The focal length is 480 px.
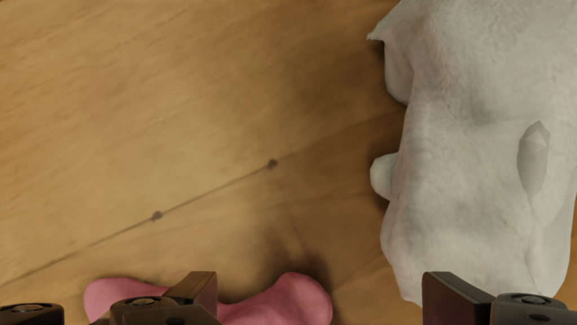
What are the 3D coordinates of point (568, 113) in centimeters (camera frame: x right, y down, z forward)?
(10.7, -1.9, 18.4)

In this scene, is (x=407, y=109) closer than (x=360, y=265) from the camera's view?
Yes

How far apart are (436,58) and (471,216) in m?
0.068

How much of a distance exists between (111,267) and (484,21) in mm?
217

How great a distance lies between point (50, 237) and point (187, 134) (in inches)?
3.66

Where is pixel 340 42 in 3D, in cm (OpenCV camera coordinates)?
(2.8, -6.5, 26.2)

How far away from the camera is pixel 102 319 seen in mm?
96

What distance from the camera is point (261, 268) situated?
0.259 meters

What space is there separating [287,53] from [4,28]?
0.511ft

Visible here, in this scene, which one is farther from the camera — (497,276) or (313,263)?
(313,263)

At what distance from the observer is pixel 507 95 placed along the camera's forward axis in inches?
7.36

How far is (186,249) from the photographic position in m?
0.260

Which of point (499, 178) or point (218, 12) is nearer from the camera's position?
point (499, 178)

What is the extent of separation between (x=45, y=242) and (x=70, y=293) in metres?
0.031

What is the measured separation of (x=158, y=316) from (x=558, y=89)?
0.175 meters

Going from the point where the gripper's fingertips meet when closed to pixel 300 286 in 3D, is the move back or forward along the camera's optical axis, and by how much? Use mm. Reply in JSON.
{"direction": "forward", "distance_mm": 92}

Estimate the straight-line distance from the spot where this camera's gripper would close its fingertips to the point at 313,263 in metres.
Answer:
0.121

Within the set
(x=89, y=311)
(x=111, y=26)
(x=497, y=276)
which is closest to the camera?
(x=497, y=276)

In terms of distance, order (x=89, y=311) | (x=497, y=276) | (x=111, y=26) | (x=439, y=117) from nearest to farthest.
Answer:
(x=497, y=276) → (x=439, y=117) → (x=89, y=311) → (x=111, y=26)

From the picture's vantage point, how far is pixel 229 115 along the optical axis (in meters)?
0.262

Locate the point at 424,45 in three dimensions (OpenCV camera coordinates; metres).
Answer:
(0.059, -0.050, 0.208)

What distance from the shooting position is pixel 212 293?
0.410ft

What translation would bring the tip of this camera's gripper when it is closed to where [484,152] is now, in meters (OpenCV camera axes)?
(0.067, -0.045, 0.047)

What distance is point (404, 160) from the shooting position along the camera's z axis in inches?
7.75

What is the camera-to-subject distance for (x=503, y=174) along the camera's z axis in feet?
0.602

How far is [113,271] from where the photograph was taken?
0.854 feet

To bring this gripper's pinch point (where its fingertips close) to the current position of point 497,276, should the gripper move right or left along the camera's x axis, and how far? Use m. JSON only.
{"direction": "right", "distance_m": 0.063}
